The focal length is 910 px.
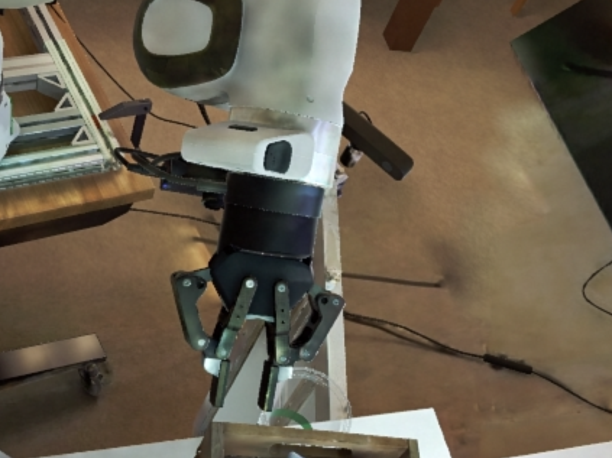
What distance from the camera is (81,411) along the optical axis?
2063mm

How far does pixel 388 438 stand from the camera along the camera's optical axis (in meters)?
0.805

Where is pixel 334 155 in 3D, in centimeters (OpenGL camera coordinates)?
(2.2, 5.4, -69.0)

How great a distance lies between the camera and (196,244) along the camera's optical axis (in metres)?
2.480

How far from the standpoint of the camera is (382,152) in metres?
1.355

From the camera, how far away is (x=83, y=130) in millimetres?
1568

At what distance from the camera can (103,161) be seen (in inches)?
60.76

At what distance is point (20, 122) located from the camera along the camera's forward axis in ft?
5.022

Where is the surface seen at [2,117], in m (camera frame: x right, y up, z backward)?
(-0.463, 0.166, -1.422)

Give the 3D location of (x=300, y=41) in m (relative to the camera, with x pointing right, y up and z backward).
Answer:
(-0.003, 0.131, -0.658)

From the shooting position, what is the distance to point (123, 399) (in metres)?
2.115

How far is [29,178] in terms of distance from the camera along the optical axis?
4.926 feet
